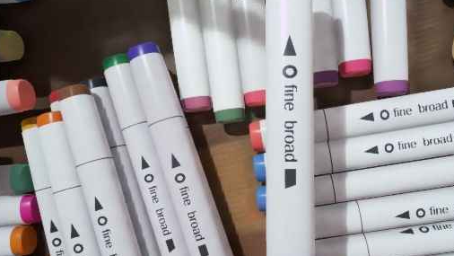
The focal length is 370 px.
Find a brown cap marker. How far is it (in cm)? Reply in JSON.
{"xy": [119, 244], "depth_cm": 16.4}
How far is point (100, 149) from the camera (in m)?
0.168
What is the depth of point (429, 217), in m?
0.168
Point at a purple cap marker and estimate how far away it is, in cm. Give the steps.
Position in the image: (203, 243)
Endpoints: (179, 223), (214, 212)
Size in the image = sqrt((214 - 179)^2 + (223 - 212)^2) = 37 px
Physical size ≈ 1.6 cm
Distance from the camera = focal length * physical size / size in the image = 370 * 1.6 / 37 = 16.0 cm
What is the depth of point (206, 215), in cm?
16.3
